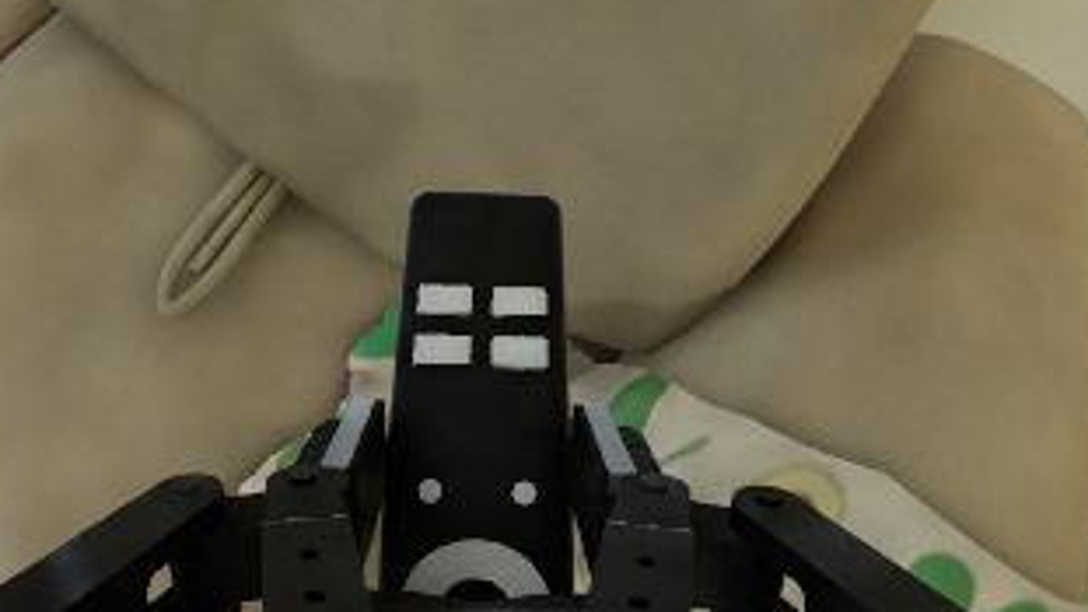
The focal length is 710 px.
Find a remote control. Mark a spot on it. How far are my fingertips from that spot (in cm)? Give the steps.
Where the fingertips would meet: at (478, 452), depth ≈ 15.2 cm
Remote control: at (467, 487), depth ≈ 14.8 cm
Ahead = object depth - fingertip depth = 14.8 - 15.2 = -0.4 cm
Right of the fingertips ≈ -0.2 cm
Down from the fingertips ≈ 0.7 cm
Distance = √(ahead² + right² + down²) = √((-0.4)² + (-0.2)² + 0.7²) = 0.8 cm
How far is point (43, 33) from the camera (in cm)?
46.2
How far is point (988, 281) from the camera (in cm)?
28.5
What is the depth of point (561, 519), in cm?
14.7
